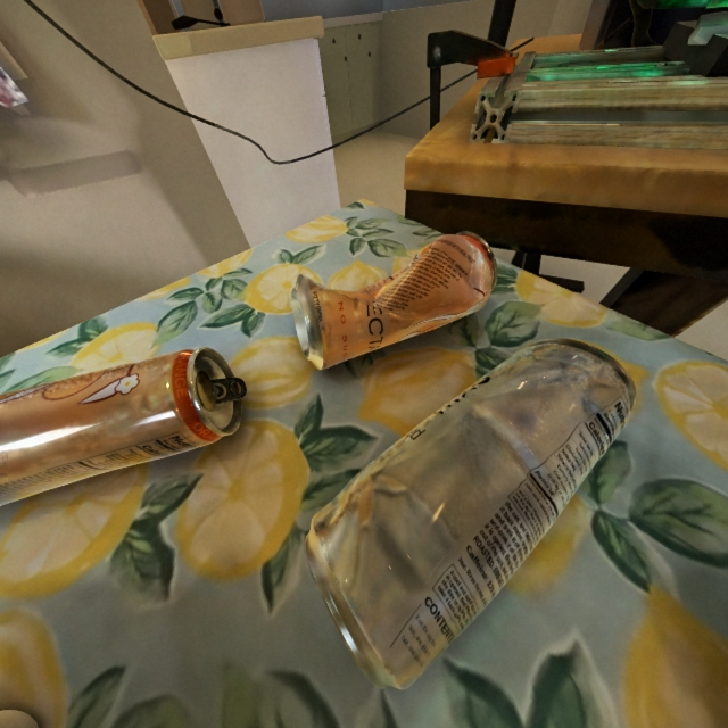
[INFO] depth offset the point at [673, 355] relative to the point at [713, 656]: 7.8 centimeters.
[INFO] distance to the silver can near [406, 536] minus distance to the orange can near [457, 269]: -9.0 centimeters.
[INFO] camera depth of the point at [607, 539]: 11.9 centimeters.
